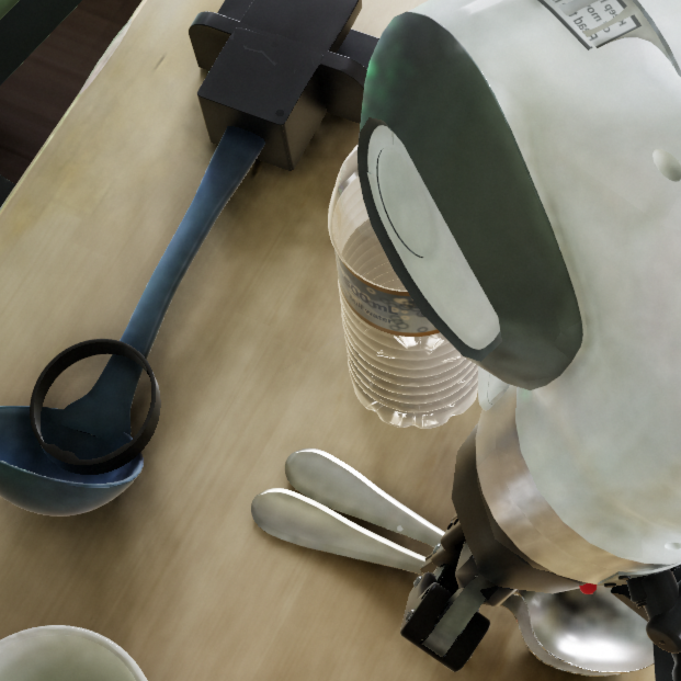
Looking at the black block seen at (260,92) and point (489,82), the camera sits closer to point (489,82).
Relative to the camera, point (497,320) sits at a depth of forty-four centimetres.
In the real scene, point (497,320) and the metal utensil seen at (306,530) are separated by thirty-two centimetres, point to point.
The distance between the lens and the metal utensil seen at (306,530) is seventy-five centimetres.
Measured from the camera, point (420,468) is seventy-six centimetres away.
Measured from the camera, point (158,462) is seventy-seven centimetres away.
Point (36,598) sits seventy-five centimetres from the camera.
